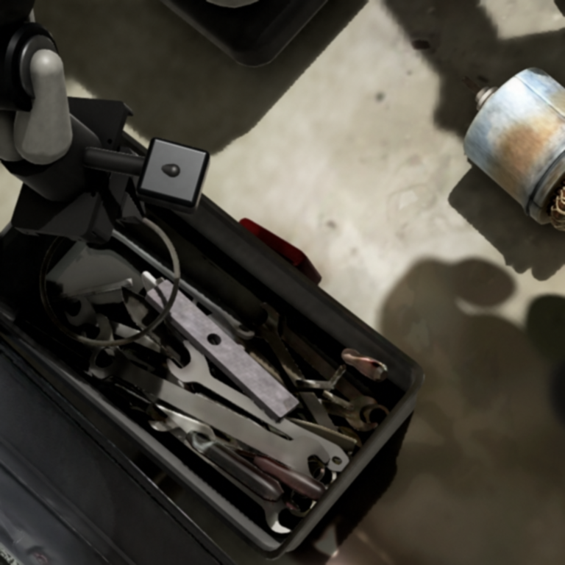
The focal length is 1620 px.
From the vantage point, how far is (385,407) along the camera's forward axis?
1.243 meters

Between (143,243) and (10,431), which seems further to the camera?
(143,243)

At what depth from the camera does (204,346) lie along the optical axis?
123.7 centimetres

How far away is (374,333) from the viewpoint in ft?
3.812

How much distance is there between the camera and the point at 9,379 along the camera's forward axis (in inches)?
48.06

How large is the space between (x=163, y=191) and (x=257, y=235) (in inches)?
6.26

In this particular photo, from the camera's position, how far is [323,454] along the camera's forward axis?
121.0cm

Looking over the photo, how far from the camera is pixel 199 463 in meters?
1.262

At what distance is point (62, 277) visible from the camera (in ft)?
4.339

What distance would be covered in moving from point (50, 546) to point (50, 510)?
0.139 feet

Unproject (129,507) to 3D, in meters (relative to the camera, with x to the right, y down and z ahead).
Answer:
(-0.112, 0.165, 1.187)

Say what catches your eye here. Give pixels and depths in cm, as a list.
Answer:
- grey metal bar (272, 399): 122.6 cm
- largest spanner (273, 444): 121.6 cm

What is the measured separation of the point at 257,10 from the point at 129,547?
1.373 ft

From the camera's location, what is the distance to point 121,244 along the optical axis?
1322mm

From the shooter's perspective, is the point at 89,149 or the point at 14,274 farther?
the point at 14,274

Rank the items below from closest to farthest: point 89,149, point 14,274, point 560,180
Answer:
point 89,149, point 560,180, point 14,274

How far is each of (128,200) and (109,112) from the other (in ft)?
0.209

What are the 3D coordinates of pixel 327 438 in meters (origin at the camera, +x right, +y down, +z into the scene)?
(0.034, 0.117, 1.221)
